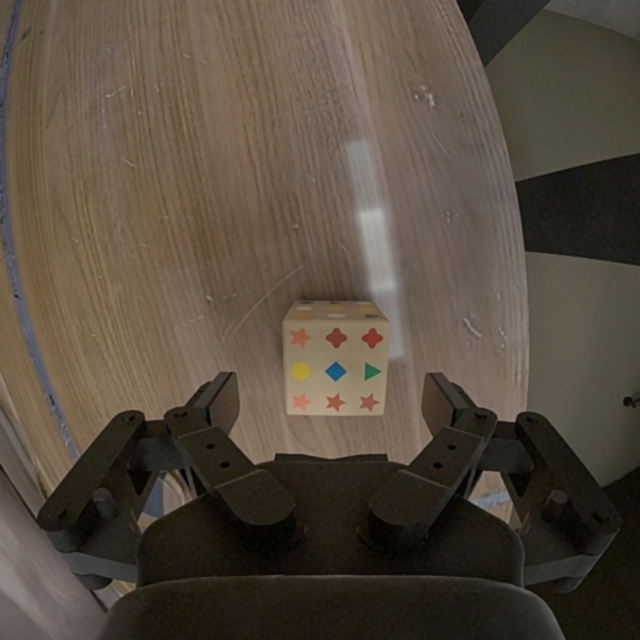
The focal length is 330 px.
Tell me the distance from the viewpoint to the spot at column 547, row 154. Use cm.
94.5 centimeters, roughly.
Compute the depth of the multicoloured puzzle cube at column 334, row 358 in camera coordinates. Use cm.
Depth: 17.5 centimeters.
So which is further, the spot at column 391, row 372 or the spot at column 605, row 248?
The spot at column 605, row 248 is further away.
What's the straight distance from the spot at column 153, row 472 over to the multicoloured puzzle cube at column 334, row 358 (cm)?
The distance is about 10.8 centimeters.
